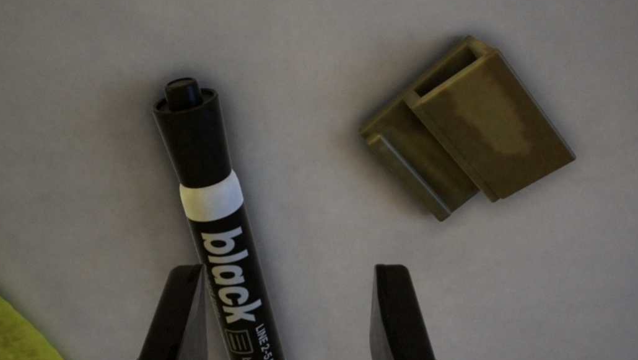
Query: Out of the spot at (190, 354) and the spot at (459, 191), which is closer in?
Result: the spot at (190, 354)
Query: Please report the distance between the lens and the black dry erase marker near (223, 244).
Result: about 0.162 meters
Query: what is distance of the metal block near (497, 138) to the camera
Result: about 0.160 meters
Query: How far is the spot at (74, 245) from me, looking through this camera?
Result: about 0.175 meters
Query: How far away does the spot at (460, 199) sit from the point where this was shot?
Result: about 0.183 meters
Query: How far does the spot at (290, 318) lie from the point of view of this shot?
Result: about 0.200 meters
